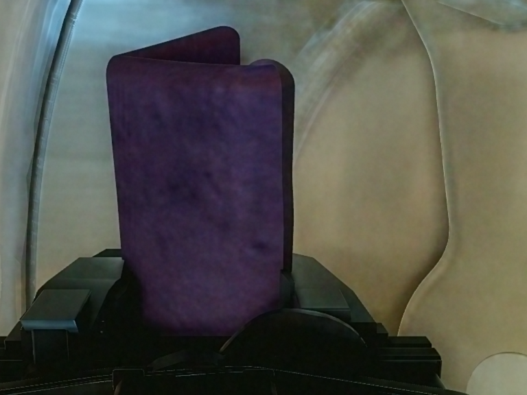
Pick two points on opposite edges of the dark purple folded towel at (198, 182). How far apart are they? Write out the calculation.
True span ≈ 4.1 cm
Edge pixels: (116, 190), (292, 175)
Apparent span = √((292 - 116)² + (190 - 175)²) = 177 px
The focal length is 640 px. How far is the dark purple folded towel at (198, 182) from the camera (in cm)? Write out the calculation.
Depth = focal length × true span / apparent span = 640 × 4.1 / 177 = 14.8 cm
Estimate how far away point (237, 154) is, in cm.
13.5
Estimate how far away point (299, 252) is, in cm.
22.0
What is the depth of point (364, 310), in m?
0.127
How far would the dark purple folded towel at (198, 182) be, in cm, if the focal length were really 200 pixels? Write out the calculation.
Depth = focal length × true span / apparent span = 200 × 4.1 / 177 = 4.6 cm
